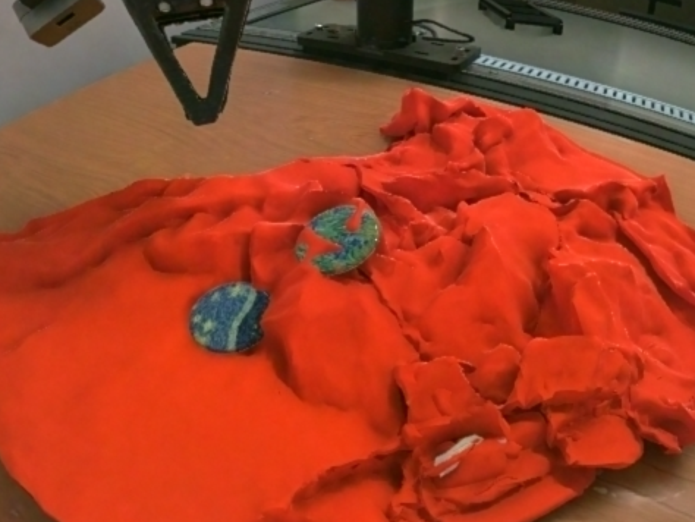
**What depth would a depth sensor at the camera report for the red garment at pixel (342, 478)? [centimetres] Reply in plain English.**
The depth of the red garment at pixel (342, 478) is 18 cm.

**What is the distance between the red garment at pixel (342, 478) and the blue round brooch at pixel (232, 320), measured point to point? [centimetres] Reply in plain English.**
The distance of the red garment at pixel (342, 478) from the blue round brooch at pixel (232, 320) is about 9 cm.

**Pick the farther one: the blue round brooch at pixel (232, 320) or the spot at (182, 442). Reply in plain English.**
In this photo, of the blue round brooch at pixel (232, 320) and the spot at (182, 442), the more distant one is the blue round brooch at pixel (232, 320).

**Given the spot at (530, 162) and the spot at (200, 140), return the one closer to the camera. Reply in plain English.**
Of the spot at (200, 140) and the spot at (530, 162), the one nearer the lens is the spot at (530, 162).

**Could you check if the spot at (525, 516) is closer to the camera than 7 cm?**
no

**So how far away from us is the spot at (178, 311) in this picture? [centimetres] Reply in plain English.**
Along the camera's viewing axis, the spot at (178, 311) is 24 cm out.

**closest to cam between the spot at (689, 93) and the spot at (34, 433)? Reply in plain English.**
Of the spot at (689, 93) and the spot at (34, 433), nearest the camera position is the spot at (34, 433).

